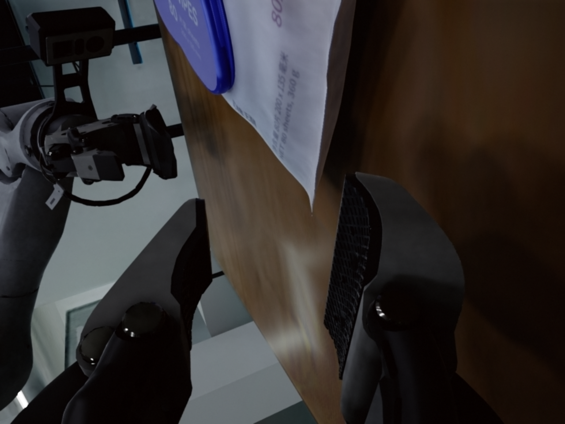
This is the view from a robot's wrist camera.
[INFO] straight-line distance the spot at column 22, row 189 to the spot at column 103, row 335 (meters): 0.474
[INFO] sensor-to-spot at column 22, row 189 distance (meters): 0.486
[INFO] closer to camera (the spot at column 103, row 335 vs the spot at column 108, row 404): spot at column 108, row 404
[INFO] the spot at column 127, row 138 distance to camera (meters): 0.413
